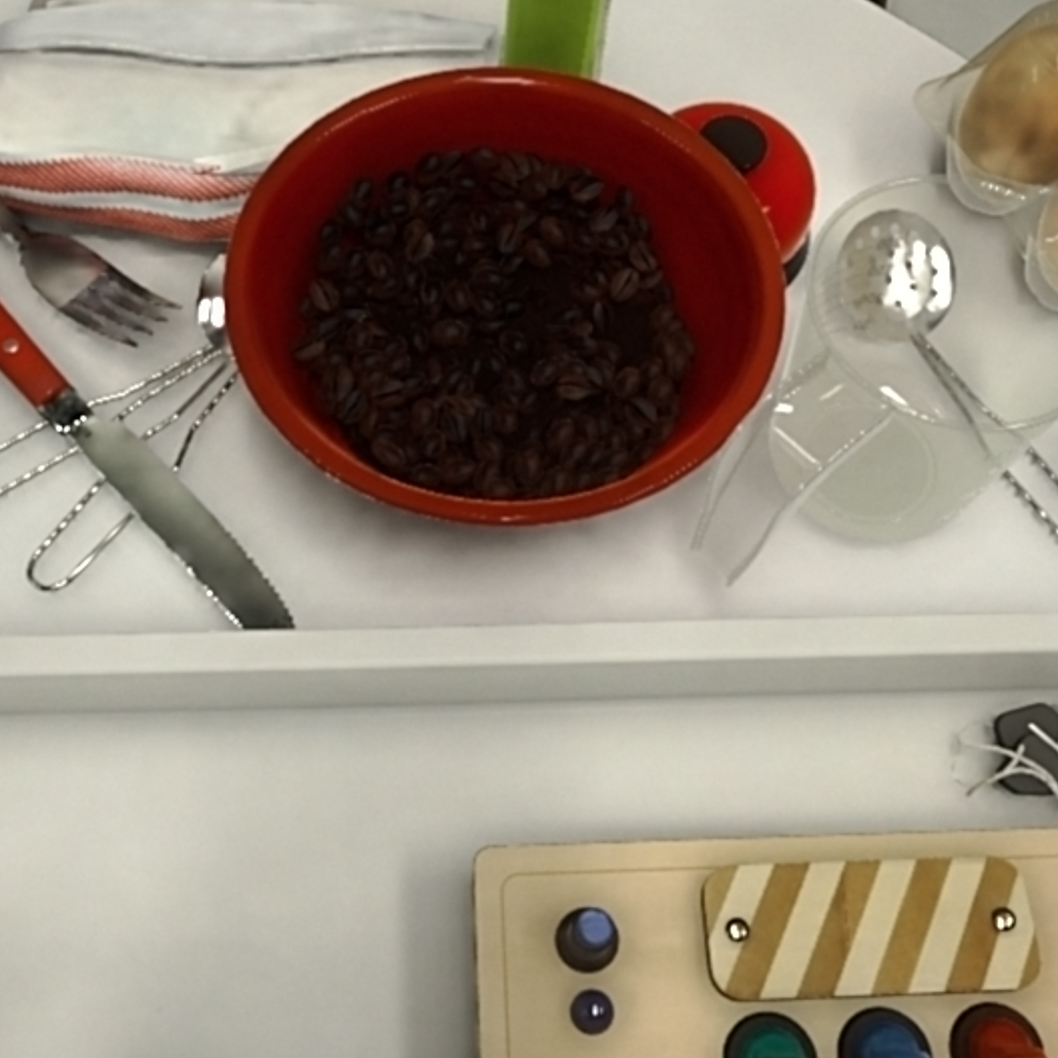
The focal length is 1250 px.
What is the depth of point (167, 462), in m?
0.40
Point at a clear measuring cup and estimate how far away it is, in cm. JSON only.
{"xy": [918, 360], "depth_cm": 40.5}
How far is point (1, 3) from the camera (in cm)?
47.2
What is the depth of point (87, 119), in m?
0.41
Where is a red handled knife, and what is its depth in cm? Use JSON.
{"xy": [225, 583], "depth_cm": 37.4}
